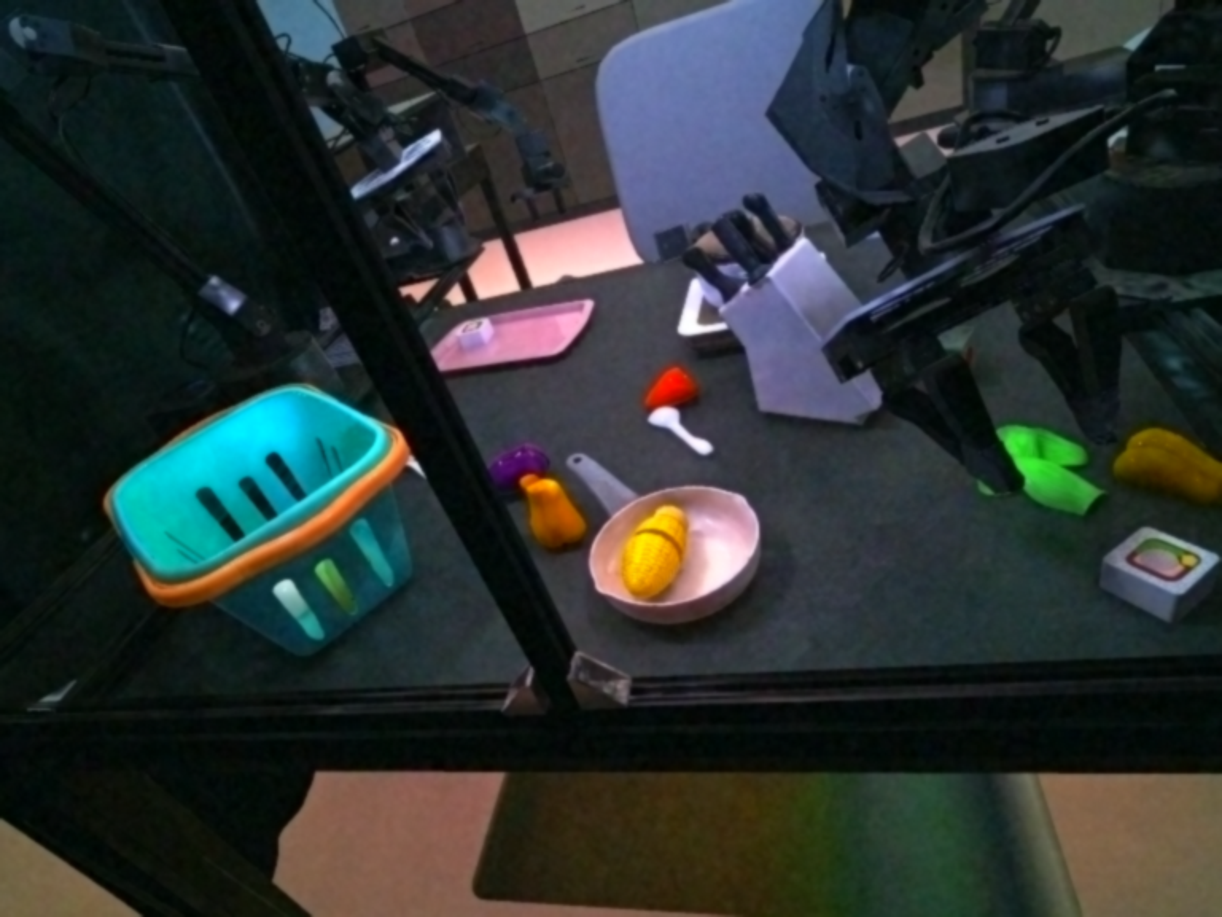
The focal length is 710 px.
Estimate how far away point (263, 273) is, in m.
1.088
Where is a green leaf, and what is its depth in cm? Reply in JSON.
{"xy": [1058, 452], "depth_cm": 48.1}
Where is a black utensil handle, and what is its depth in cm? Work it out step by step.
Pixel: (724, 236)
Opposite edges: (712, 225), (762, 277)
Span in pixels = √((762 − 712)² + (277 − 225)²) = 72 px
Real span ≈ 5.5 cm
Depth = focal length × real span / span in pixels = 710 × 5.5 / 72 = 54.2 cm
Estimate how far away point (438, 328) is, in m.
1.066
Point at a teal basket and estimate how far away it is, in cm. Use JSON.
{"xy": [226, 457], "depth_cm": 64.7}
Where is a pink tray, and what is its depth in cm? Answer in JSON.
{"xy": [538, 331], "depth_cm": 93.3}
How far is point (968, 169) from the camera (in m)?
0.305
